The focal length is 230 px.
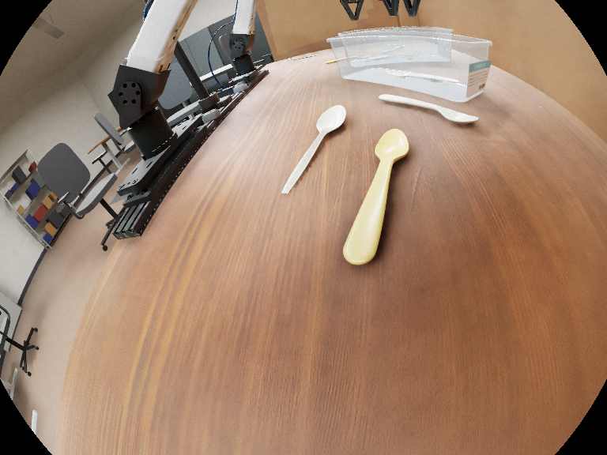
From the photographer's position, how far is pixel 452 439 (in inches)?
2.47

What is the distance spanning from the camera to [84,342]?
6.09 inches

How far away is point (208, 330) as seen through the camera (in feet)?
0.463

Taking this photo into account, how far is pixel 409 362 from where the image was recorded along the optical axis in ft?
0.323

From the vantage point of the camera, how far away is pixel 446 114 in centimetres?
23.2

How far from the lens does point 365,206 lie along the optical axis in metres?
0.163

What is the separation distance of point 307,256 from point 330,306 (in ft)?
0.135

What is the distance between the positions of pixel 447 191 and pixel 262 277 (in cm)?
16.0

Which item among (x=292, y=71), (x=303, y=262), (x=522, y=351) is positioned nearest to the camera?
(x=522, y=351)

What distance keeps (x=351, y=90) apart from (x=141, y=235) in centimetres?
41.3

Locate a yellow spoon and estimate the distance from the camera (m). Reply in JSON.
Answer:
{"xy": [369, 238], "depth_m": 0.145}

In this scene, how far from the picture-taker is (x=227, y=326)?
140 mm

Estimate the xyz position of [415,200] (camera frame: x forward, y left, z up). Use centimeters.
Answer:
(16.8, -8.8, 2.1)

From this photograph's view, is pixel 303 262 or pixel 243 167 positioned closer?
pixel 303 262

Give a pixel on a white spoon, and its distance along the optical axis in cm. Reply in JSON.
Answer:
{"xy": [328, 118], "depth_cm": 28.7}

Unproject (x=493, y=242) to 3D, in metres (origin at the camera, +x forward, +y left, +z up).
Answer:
(0.124, -0.131, -0.011)

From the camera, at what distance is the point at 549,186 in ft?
0.428

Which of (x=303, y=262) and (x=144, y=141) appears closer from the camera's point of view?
(x=303, y=262)

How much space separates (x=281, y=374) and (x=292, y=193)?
0.151 metres
